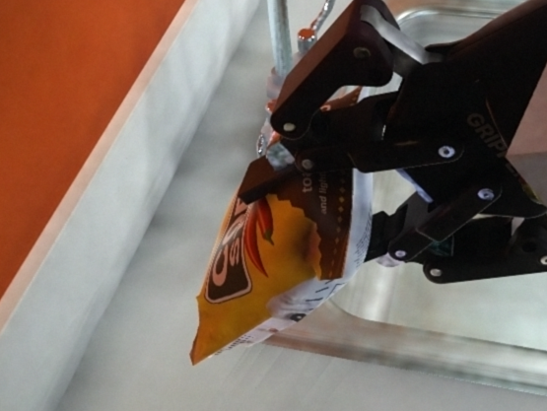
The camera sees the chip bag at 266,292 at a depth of 324mm.
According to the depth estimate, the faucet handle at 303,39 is 726mm from the camera.
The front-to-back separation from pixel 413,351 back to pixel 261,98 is 213mm.
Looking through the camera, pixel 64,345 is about 566mm away.
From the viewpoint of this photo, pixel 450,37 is 878mm away.
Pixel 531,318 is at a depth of 707mm.
